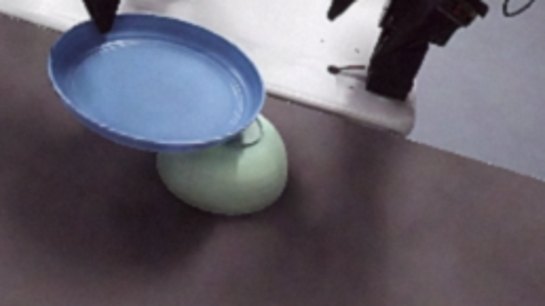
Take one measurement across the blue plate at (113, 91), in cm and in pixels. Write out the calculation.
Actual size ≈ 19.7 cm
Opposite edges: (48, 56), (261, 109)
Size in the image = √((261 - 48)² + (109 - 56)²) = 219 px
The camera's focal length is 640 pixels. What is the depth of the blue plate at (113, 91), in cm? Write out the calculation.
Distance = focal length × actual size / size in the image = 640 × 19.7 / 219 = 57.6 cm
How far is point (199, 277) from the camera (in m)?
0.55
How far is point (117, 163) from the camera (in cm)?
63.7
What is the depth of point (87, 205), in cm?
58.9
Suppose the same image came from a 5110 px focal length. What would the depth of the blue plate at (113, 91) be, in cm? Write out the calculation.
Distance = focal length × actual size / size in the image = 5110 × 19.7 / 219 = 459.7 cm
